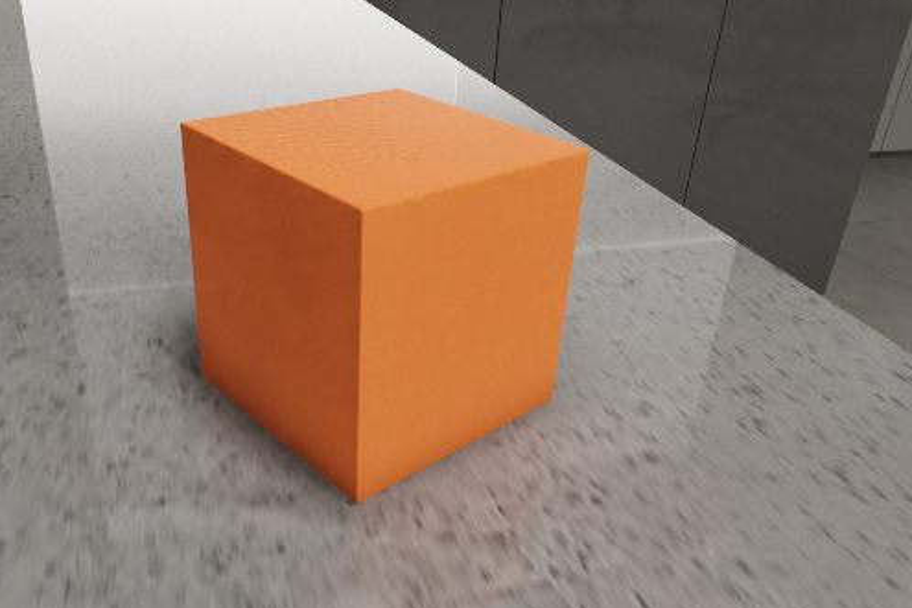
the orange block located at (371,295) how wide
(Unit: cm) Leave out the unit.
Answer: 8
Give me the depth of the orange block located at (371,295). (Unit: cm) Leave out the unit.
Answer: 14
